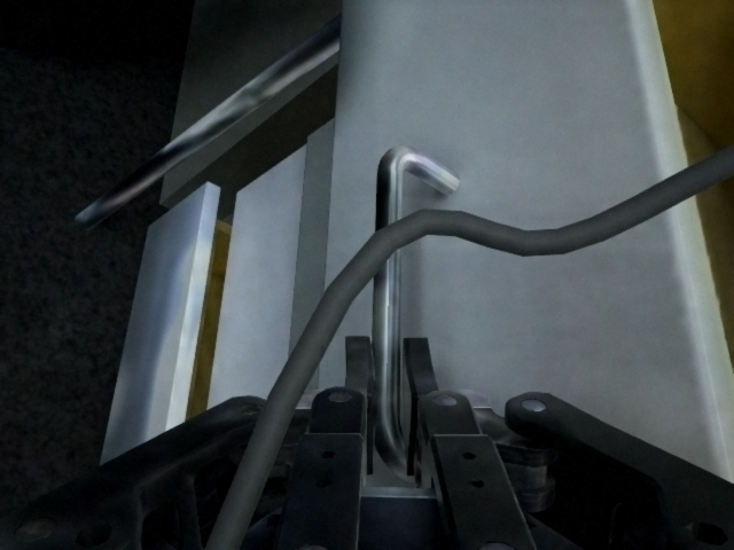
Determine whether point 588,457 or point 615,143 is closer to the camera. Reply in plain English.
I'd say point 588,457.
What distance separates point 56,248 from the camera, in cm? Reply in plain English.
That's 94.3 centimeters.
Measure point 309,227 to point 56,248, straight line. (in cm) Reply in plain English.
I get 44.3 centimeters.
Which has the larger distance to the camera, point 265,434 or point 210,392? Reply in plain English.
The farther one is point 210,392.
